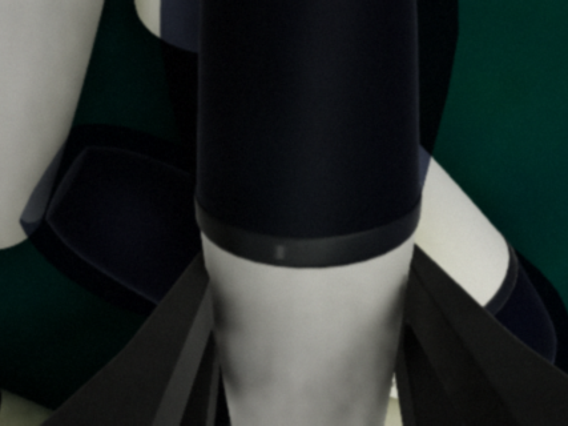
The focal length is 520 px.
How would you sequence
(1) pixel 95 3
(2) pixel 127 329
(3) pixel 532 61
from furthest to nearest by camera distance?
(2) pixel 127 329 > (3) pixel 532 61 > (1) pixel 95 3

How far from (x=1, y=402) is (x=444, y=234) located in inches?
5.62

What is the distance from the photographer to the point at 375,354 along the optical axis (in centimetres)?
8.5

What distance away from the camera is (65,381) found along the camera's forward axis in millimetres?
180

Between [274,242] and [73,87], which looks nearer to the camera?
[274,242]

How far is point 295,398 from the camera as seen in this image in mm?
85

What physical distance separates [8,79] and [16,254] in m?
0.076

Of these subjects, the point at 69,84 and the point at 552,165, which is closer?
the point at 69,84

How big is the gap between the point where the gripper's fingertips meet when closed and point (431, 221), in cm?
4.0

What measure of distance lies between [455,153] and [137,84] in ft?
0.299

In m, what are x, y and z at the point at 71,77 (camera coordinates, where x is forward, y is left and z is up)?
(0.100, 0.041, 0.026)

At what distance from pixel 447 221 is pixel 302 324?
0.064 meters

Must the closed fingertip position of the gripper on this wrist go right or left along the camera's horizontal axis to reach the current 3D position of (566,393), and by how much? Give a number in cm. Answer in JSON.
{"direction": "right", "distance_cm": 2.5}

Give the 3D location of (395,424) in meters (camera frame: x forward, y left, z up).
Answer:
(0.176, -0.038, -0.071)

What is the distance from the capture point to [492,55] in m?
0.138

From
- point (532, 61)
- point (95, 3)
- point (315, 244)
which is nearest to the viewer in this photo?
point (315, 244)

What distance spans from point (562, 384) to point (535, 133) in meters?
0.115

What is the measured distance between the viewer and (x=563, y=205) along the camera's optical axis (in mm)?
169

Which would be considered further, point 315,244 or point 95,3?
point 95,3

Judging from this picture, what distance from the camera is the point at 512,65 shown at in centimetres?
14.0

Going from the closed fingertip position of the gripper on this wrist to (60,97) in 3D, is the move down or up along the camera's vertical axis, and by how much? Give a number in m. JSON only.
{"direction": "up", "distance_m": 0.033}

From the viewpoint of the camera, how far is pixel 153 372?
0.201 ft

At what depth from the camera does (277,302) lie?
0.076 meters

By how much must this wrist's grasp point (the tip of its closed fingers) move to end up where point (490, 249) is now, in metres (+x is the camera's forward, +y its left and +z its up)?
(0.035, -0.050, 0.001)

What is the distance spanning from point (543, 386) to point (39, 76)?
0.299 ft

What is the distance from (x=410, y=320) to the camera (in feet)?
0.277

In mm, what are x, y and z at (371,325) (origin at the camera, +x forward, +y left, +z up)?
(81, -14, -17)
